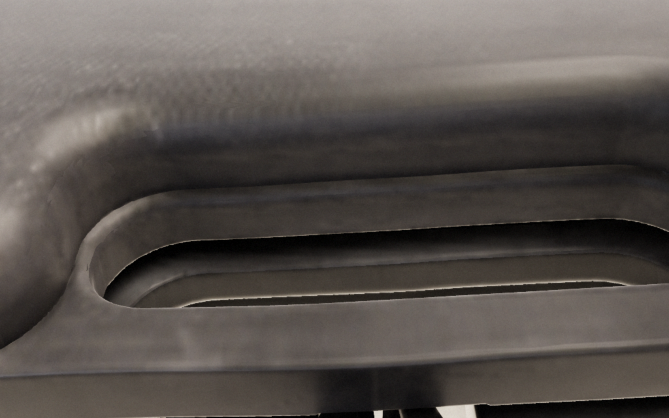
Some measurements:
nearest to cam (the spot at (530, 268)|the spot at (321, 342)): the spot at (321, 342)
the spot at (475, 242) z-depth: 5.4 inches
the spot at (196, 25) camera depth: 5.5 inches
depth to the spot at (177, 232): 5.2 inches
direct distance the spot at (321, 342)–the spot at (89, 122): 2.0 inches
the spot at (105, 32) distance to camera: 5.5 inches
